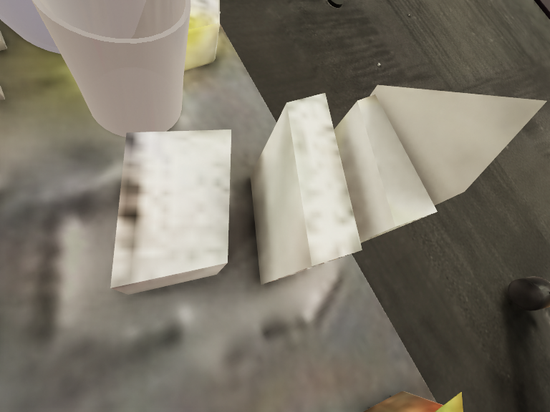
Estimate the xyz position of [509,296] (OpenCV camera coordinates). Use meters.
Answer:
(0.405, 0.156, 0.487)

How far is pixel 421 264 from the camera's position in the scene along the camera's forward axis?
18.07 inches

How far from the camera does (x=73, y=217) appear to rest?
0.20 m

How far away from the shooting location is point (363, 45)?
612 millimetres

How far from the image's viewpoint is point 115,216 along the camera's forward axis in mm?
204

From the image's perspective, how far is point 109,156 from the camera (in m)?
0.22

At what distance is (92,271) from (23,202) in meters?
0.07

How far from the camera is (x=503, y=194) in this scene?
1.906ft

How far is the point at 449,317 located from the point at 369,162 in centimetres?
40.3

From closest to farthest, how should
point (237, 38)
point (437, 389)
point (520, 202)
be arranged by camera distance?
point (437, 389), point (237, 38), point (520, 202)

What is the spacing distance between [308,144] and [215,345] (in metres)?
0.15

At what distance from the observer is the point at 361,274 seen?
247 mm

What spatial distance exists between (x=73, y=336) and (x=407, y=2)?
0.94m

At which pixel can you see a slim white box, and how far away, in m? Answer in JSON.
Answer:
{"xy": [297, 179], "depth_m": 0.147}

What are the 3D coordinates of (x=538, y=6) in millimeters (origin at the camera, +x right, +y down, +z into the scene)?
(922, -699, 986)

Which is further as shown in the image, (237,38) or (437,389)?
(237,38)

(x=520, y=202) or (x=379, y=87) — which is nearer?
(x=379, y=87)

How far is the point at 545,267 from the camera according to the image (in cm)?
54.3
